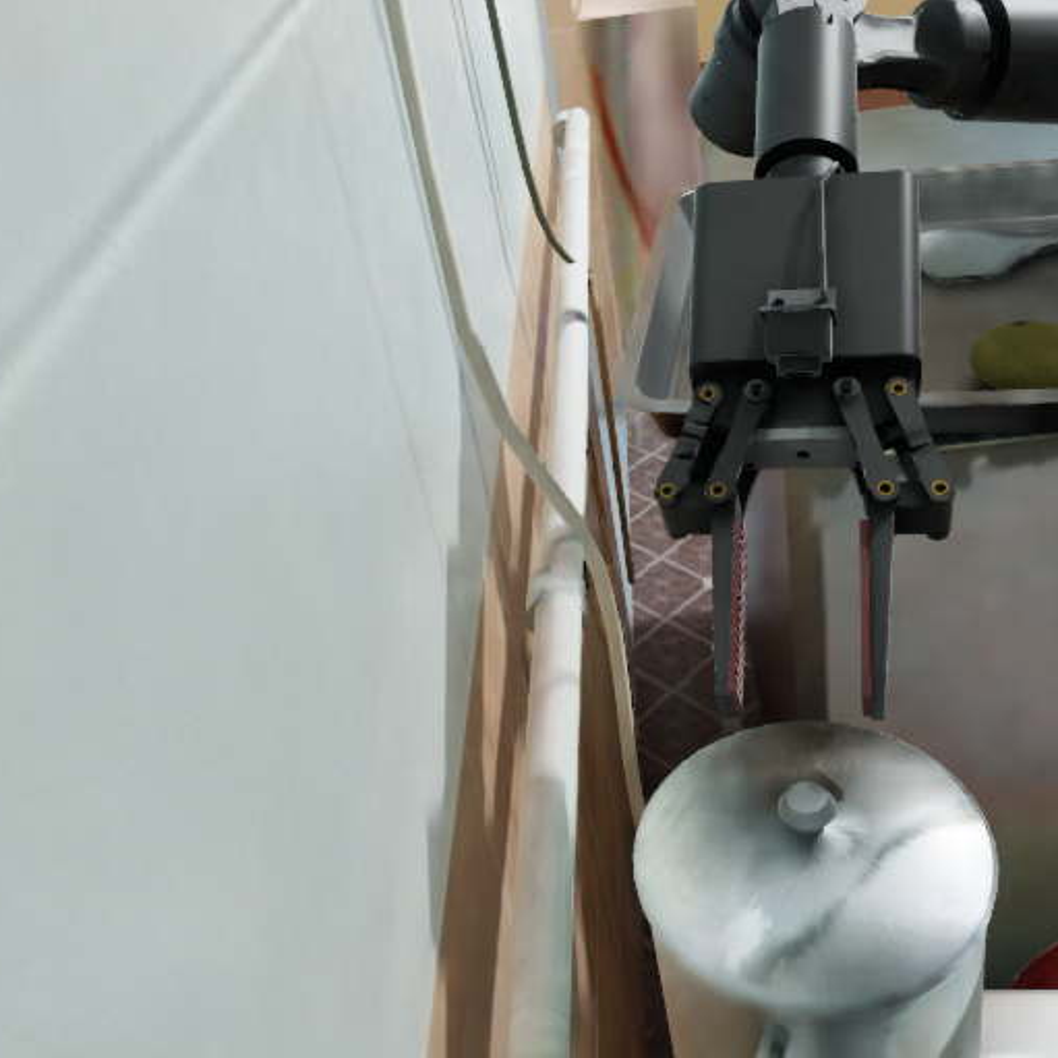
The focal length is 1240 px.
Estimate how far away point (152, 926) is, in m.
0.233
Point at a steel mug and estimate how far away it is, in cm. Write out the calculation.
Position in the image: (789, 874)
Edge pixels: (638, 889), (997, 889)
Span in the image = 997 - 638 = 359 px
Physical span ≈ 12.0 cm
Depth = focal length × physical span / span in the image = 1240 × 12.0 / 359 = 41.4 cm
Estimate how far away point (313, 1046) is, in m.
0.312
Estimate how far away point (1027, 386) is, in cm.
84.3
